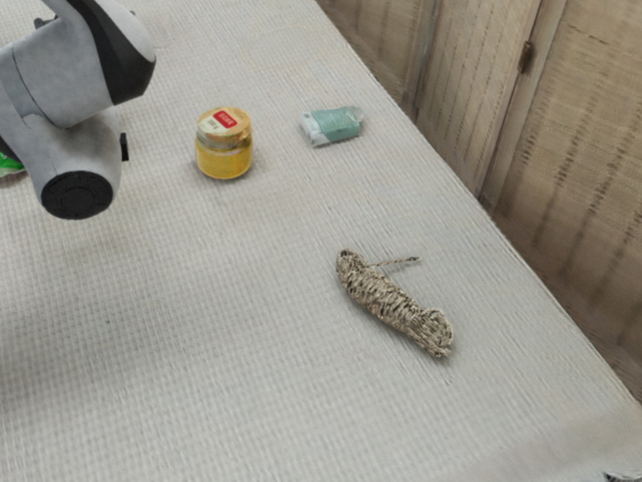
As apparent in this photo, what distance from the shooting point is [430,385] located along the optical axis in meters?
0.92

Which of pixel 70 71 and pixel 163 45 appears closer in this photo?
pixel 70 71

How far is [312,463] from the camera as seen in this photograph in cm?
85.1

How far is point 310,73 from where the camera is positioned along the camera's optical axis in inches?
50.98

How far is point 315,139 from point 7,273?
1.538 ft

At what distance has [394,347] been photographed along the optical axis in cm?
95.4

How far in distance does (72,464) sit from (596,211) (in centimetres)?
85.3

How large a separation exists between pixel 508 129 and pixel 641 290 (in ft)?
1.10

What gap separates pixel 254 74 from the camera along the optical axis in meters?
1.29

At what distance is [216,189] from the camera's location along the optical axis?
111.0cm

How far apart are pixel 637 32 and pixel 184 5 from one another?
0.77 m

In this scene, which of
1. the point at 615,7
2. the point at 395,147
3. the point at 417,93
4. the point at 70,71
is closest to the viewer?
the point at 70,71

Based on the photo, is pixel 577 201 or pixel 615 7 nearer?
pixel 615 7

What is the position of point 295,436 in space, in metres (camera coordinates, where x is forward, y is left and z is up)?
(0.871, 0.028, -0.213)

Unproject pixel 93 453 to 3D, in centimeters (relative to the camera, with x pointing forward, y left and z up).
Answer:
(84.3, 24.2, -22.6)

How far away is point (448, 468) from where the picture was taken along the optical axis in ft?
2.81

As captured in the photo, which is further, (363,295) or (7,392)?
(363,295)

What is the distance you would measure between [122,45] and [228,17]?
704mm

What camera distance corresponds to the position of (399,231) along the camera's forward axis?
1.08m

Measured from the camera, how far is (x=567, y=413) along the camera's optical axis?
90.9 cm

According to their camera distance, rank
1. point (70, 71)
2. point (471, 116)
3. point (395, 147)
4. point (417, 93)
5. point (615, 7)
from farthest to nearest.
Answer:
point (417, 93), point (471, 116), point (395, 147), point (615, 7), point (70, 71)

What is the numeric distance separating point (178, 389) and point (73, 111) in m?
0.34

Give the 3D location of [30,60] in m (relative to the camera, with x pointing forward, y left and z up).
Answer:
(0.721, 0.268, 0.166)
